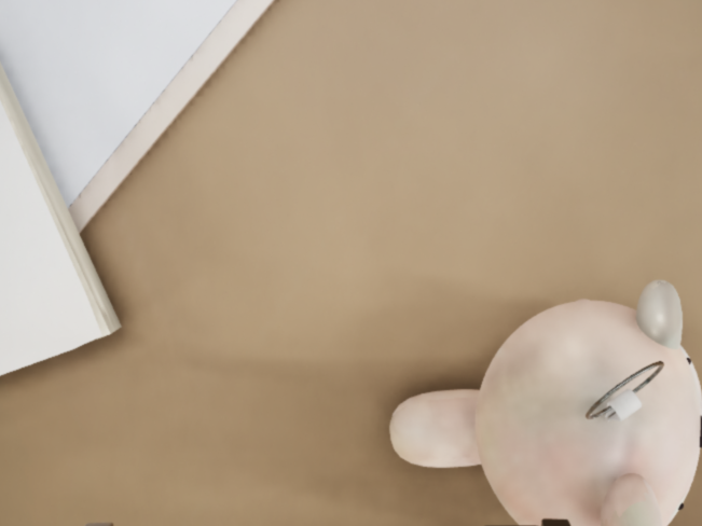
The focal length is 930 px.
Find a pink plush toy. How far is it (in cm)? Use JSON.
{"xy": [630, 428], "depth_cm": 25.2}
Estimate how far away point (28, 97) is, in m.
0.317
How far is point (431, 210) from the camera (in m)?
0.331
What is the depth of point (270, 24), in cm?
32.1
